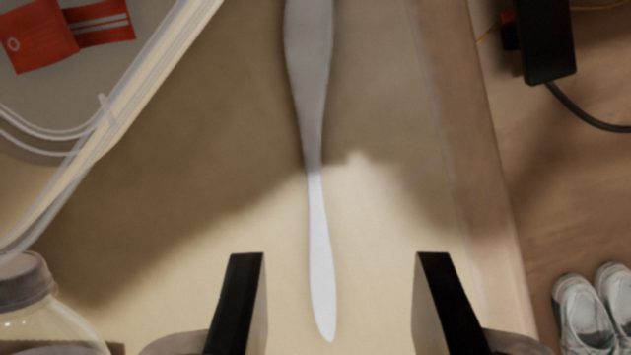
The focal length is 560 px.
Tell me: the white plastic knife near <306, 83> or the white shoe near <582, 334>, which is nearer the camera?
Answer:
the white plastic knife
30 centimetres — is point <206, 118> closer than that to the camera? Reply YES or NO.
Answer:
YES
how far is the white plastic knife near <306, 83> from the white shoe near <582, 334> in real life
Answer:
108.1 centimetres
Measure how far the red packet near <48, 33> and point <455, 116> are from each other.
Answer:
15.5 centimetres
